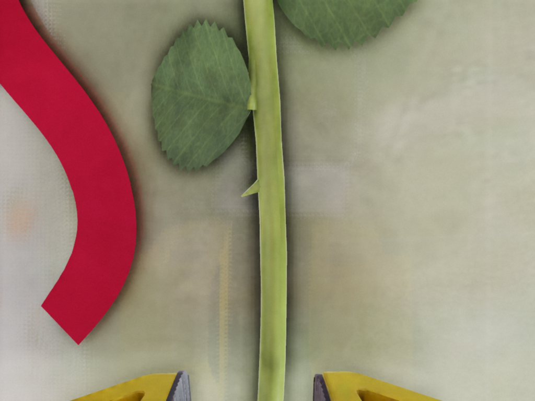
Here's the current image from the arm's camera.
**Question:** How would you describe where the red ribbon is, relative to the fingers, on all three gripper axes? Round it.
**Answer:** 3 cm to the left, 4 cm up and 3 cm forward

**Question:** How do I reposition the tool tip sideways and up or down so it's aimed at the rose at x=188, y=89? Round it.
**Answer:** 1 cm to the left and 4 cm up

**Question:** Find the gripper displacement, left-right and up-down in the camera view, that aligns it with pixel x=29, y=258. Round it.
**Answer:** 4 cm to the left and 1 cm up

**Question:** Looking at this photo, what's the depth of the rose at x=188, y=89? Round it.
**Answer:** approximately 10 cm

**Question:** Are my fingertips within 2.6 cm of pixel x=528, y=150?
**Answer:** no

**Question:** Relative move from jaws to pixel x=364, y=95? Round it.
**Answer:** 2 cm to the right, 4 cm up and 3 cm forward

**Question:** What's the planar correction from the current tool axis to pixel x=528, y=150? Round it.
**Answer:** 5 cm to the right and 3 cm up

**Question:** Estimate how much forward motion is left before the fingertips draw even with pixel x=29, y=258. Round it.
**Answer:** approximately 2 cm

